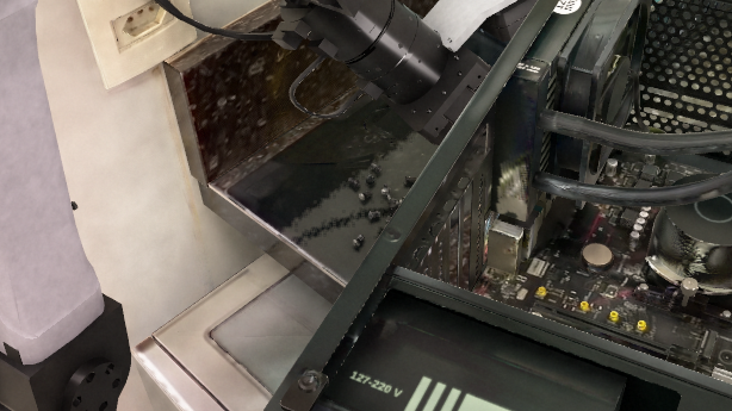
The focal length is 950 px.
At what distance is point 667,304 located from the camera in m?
0.631

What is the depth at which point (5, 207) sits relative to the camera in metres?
0.418

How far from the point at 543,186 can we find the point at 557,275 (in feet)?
0.270

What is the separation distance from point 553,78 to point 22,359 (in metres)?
0.353

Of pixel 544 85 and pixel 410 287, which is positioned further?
pixel 544 85

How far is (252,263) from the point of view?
81.3 cm

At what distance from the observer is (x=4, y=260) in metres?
0.431

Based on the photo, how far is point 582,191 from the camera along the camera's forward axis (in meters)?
0.595

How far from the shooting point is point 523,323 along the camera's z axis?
0.426 metres

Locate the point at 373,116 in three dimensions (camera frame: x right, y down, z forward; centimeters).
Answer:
(0.7, -7.7, 82.5)

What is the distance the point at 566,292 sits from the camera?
2.128 feet

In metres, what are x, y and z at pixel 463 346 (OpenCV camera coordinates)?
(0.045, 0.065, 0.437)

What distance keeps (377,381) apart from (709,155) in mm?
431

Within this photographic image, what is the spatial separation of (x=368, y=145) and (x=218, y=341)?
0.202 m

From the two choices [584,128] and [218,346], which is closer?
[584,128]

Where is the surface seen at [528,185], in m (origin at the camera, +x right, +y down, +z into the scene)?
(0.104, -0.013, 0.608)

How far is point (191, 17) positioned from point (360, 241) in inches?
8.19

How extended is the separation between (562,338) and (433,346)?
0.059m

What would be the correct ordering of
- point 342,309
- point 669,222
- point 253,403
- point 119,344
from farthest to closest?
point 253,403
point 669,222
point 119,344
point 342,309

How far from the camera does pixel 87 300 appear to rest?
1.567 ft

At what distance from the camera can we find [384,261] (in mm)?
448

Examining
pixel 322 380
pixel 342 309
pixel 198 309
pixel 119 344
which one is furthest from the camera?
pixel 198 309
